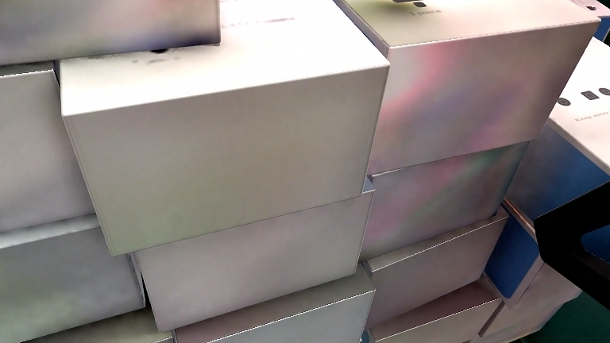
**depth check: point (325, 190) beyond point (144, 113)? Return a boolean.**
True

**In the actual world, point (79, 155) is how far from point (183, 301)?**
Around 6.0 centimetres

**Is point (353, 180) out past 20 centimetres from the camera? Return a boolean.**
False

